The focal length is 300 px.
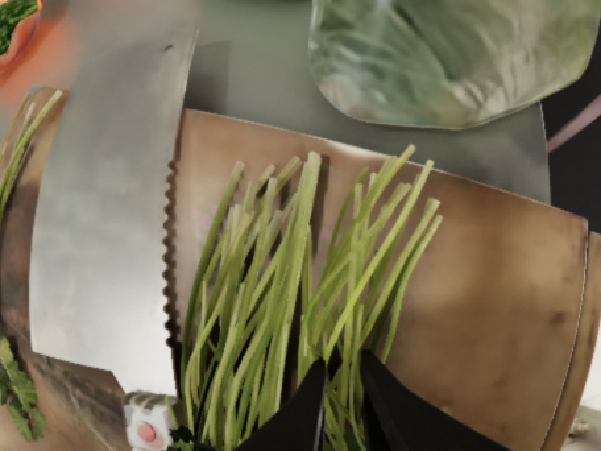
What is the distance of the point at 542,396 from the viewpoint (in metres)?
0.095

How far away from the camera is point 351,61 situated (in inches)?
4.40

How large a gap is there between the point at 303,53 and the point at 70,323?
204 mm

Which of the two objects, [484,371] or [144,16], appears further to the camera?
[144,16]

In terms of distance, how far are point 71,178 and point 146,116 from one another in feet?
0.184

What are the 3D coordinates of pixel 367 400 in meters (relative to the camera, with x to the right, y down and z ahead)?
(0.021, 0.060, 0.089)

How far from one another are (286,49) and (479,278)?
0.565 ft

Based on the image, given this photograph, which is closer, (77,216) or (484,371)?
(484,371)

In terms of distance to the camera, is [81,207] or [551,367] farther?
[81,207]

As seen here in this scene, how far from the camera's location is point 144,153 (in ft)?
0.426

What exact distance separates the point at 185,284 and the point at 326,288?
59 millimetres

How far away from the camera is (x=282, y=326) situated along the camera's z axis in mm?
103

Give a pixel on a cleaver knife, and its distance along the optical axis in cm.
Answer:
(107, 210), 12.5 cm

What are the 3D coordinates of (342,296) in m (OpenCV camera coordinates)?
(0.016, 0.028, 0.114)

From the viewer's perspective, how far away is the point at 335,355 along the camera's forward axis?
0.110m

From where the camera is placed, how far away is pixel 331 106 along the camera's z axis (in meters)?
0.160

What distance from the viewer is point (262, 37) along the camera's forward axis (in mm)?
175

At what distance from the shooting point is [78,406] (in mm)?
111
